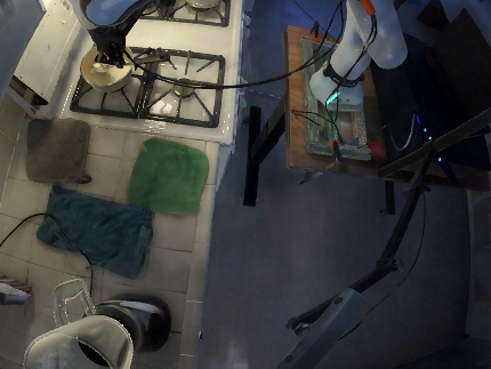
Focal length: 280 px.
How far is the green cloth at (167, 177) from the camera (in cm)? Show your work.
True span ≈ 19.6 cm
Endpoints: (133, 167), (204, 188)
Span in pixels = sqrt((204 - 133)^2 + (188 - 167)^2) = 74 px
Distance from the camera = focal length * true span / span in pixels = 280 * 19.6 / 74 = 74.2 cm
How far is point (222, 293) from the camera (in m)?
1.459
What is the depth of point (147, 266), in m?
0.648
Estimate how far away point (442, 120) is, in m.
0.758
